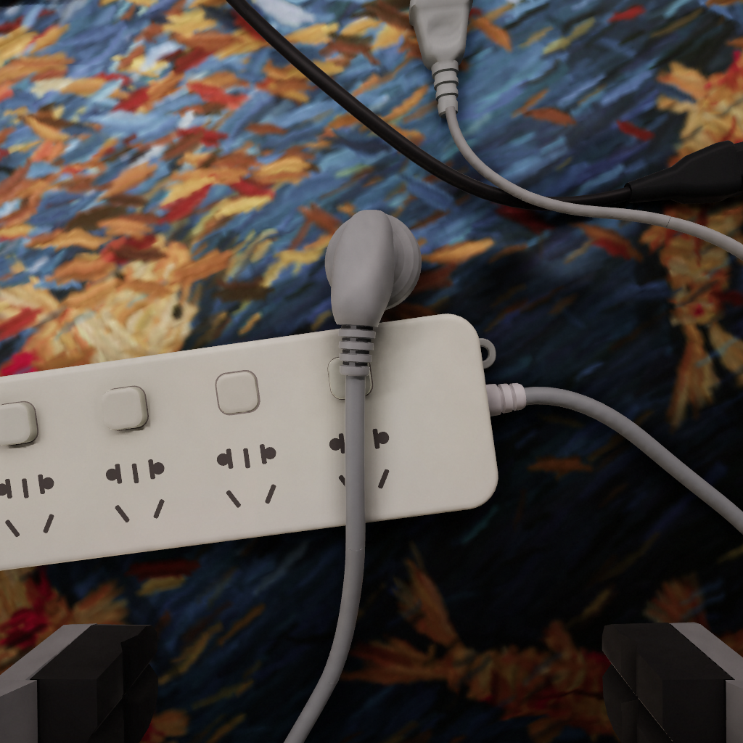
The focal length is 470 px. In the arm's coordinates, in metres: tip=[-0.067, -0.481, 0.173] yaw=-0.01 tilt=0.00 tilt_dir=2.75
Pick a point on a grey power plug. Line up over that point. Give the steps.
Grey power plug: pixel (360, 261)
Where the gripper would land: (380, 510)
Offset right in the image ≈ -0.005 m
Offset up in the image ≈ 0.087 m
Image right, in the arm's axes = (cos(yaw), sin(yaw)) = (cos(-0.01), sin(-0.01)) = (1.000, -0.010)
Image up, in the arm's axes = (-sin(yaw), cos(yaw)) = (0.010, 1.000)
Move = offset right · image right + offset up · image up = -0.005 · (1.000, -0.010) + 0.087 · (0.010, 1.000) = (-0.004, 0.087) m
Target = tip + move = (-0.067, -0.481) + (-0.004, 0.087) = (-0.071, -0.394) m
Distance to move = √((-0.004)² + 0.087²) = 0.087 m
Already lined up (within 0.02 m)? 0.087 ≥ 0.02, so no
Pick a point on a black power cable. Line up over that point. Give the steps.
Black power cable: pixel (290, 55)
Where the gripper would land: (380, 510)
Offset right in the image ≈ -0.033 m
Offset up in the image ≈ 0.175 m
Image right, in the arm's axes = (cos(yaw), sin(yaw)) = (cos(-0.01), sin(-0.01)) = (1.000, -0.010)
Image up, in the arm's axes = (-sin(yaw), cos(yaw)) = (0.010, 1.000)
Move = offset right · image right + offset up · image up = -0.033 · (1.000, -0.010) + 0.175 · (0.010, 1.000) = (-0.031, 0.175) m
Target = tip + move = (-0.067, -0.481) + (-0.031, 0.175) = (-0.098, -0.306) m
Distance to move = √((-0.031)² + 0.175²) = 0.178 m
Already lined up (within 0.02 m)? 0.178 ≥ 0.02, so no
